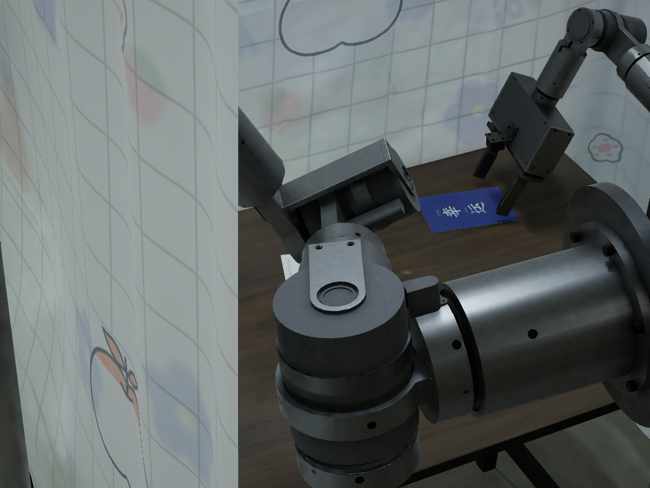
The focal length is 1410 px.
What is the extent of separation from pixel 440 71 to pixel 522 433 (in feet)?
2.211

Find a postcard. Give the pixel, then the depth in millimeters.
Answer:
(456, 217), 2209 millimeters

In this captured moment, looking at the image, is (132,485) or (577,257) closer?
(577,257)

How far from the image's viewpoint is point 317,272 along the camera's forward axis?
46.05 inches

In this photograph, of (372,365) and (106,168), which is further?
(106,168)

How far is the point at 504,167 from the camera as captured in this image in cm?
232.9

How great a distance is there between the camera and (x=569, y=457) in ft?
9.303

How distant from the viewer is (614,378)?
3.992ft

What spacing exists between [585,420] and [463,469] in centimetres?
94.0

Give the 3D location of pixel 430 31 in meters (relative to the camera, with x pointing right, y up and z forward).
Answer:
(0.166, 0.333, 2.209)

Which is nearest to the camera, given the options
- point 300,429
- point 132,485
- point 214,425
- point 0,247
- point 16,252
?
point 0,247

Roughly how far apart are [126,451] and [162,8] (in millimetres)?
573

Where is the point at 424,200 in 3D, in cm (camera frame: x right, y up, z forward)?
(15.8, 6.9, 224.2)

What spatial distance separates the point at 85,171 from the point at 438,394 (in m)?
0.382

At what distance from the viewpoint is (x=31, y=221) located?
1.697 meters

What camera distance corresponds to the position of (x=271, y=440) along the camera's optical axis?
1.810 metres

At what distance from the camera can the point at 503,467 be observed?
9.206 feet

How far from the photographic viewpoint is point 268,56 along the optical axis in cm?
208.4
